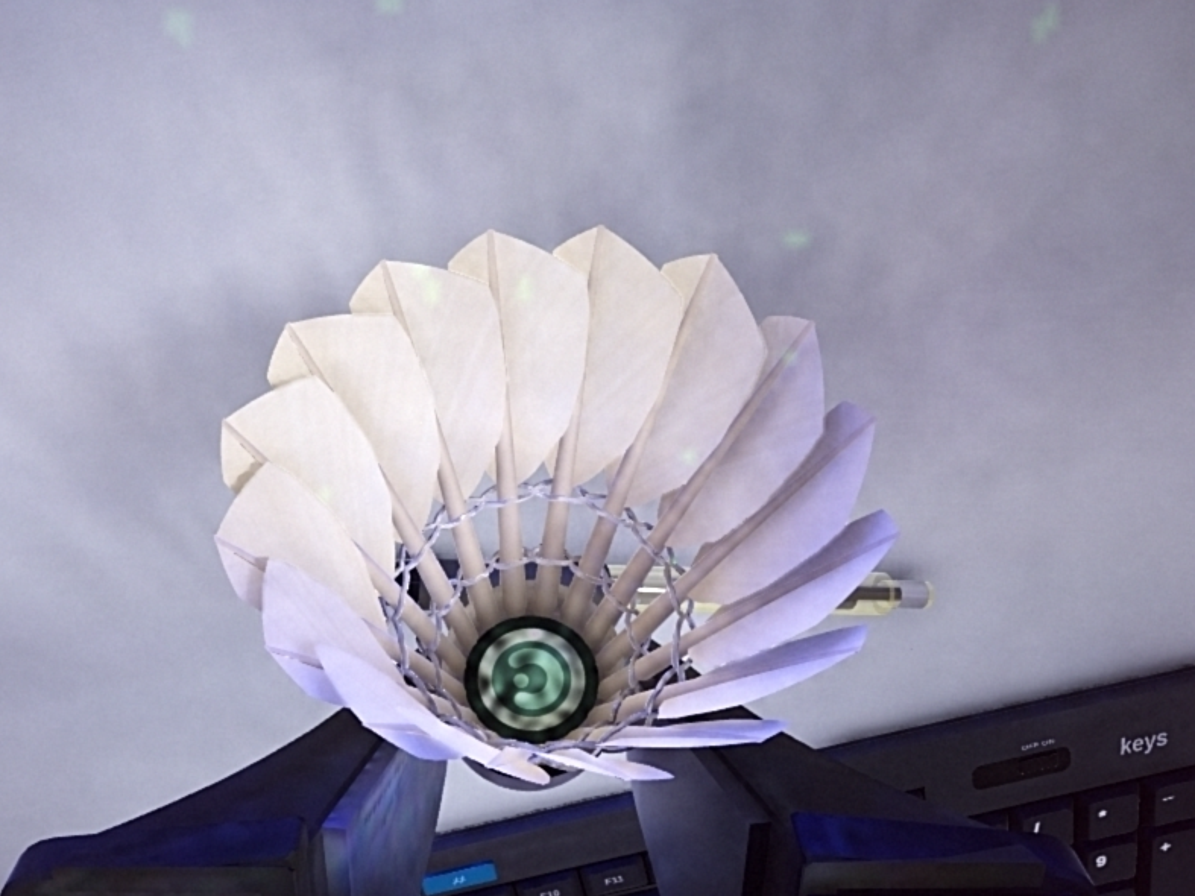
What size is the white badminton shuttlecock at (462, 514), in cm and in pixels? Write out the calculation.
Physical size ~ 6.5 cm
Endpoints: (214, 538), (863, 477)
Size in pixels = sqrt((863 - 214)**2 + (538 - 477)**2) = 652 px
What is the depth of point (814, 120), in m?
0.180
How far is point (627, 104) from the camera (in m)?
0.173
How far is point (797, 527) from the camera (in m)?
0.127
